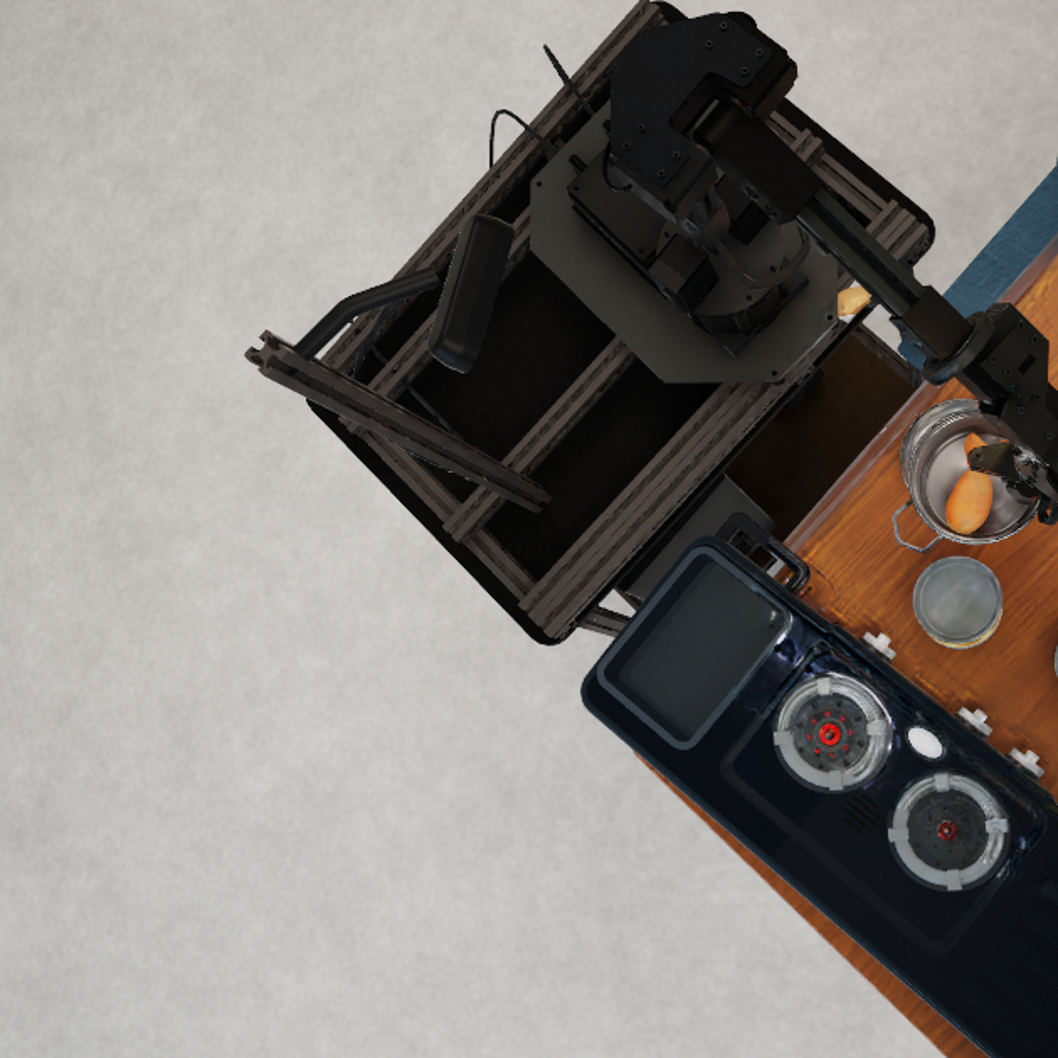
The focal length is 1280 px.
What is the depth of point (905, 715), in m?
0.97
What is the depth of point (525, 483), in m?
1.07
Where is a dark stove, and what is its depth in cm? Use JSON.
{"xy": [739, 640], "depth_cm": 103.7}
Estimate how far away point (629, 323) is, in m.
1.07
